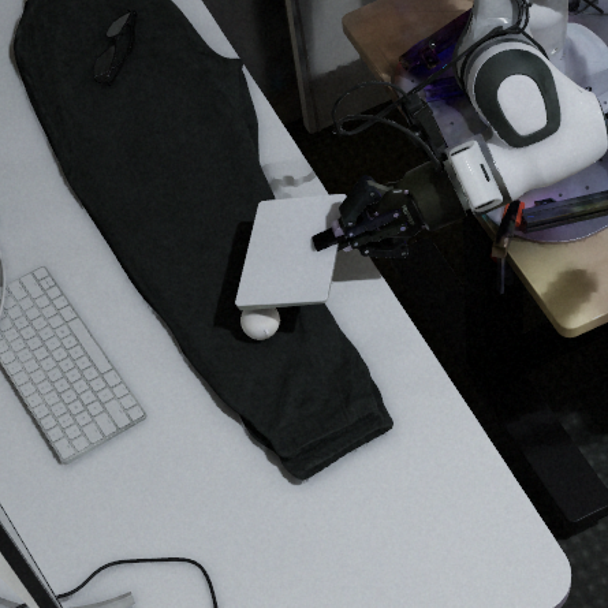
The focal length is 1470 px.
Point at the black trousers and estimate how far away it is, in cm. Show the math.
Position in the image: (150, 144)
Endpoints: (116, 257), (268, 184)
Apparent size = √((268 - 116)² + (257 - 184)²) = 169 px
Actual size ≈ 22.1 cm
Depth = focal length · actual size / apparent size = 1470 · 22.1 / 169 = 192.2 cm
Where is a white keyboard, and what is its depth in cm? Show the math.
Position in the image: (64, 399)
Endpoints: (16, 388), (95, 339)
Apparent size = √((95 - 16)² + (388 - 339)²) = 93 px
Actual size ≈ 11.5 cm
Depth = focal length · actual size / apparent size = 1470 · 11.5 / 93 = 181.8 cm
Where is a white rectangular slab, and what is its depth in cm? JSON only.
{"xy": [269, 260], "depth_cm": 175.2}
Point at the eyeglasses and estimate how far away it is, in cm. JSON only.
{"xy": [107, 60], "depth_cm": 209.4}
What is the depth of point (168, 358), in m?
1.794
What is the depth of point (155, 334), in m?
1.821
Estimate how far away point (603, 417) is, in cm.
266.4
